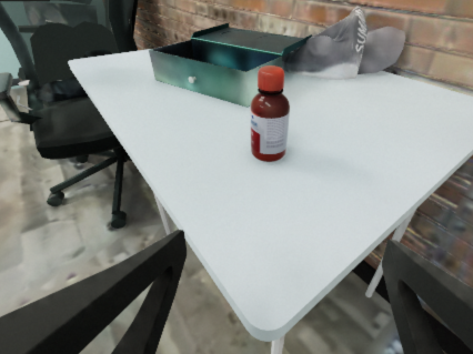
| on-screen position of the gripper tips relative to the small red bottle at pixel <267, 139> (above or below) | below |
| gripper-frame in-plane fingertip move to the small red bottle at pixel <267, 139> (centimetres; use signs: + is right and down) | [-2, 3] |
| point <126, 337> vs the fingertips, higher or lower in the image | lower |
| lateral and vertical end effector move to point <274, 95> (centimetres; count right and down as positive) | [-1, -2] |
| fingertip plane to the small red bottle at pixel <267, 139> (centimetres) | 20 |
